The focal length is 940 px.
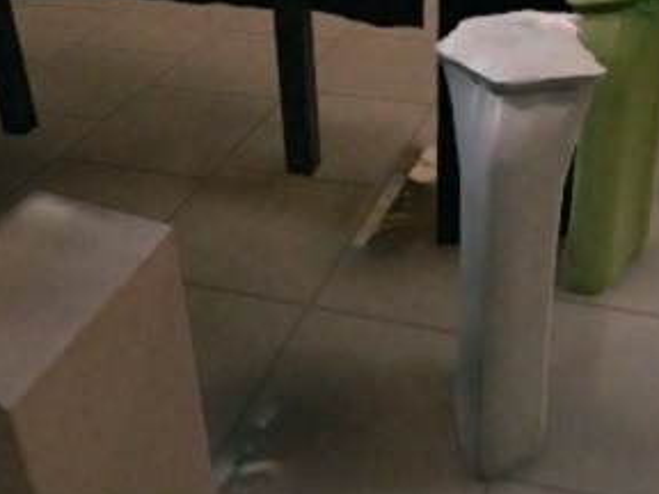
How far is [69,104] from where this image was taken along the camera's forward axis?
6.496 feet

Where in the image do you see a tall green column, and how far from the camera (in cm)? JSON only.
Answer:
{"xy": [607, 225], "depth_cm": 127.4}

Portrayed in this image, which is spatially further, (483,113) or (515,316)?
(515,316)

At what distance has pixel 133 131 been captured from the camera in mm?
1856

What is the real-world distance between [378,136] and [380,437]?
30.91 inches

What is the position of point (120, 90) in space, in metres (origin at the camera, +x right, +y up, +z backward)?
(-0.453, 0.340, -2.027)

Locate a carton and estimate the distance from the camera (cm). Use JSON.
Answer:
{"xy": [56, 435], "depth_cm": 58.5}

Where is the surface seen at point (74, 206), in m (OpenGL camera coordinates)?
(-0.193, 0.031, -0.716)

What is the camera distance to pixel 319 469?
1.100 metres

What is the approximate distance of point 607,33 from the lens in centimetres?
113.3

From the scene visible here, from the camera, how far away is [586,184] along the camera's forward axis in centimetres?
123.9

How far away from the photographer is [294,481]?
1.088 meters

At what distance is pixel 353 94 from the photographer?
6.390ft

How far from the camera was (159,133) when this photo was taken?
184.1cm

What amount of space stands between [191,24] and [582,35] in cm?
141.8

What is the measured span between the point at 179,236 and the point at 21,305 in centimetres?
91.4

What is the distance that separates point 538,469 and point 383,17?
798 millimetres

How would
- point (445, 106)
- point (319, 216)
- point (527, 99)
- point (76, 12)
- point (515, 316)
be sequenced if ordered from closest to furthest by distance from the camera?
1. point (527, 99)
2. point (515, 316)
3. point (445, 106)
4. point (319, 216)
5. point (76, 12)
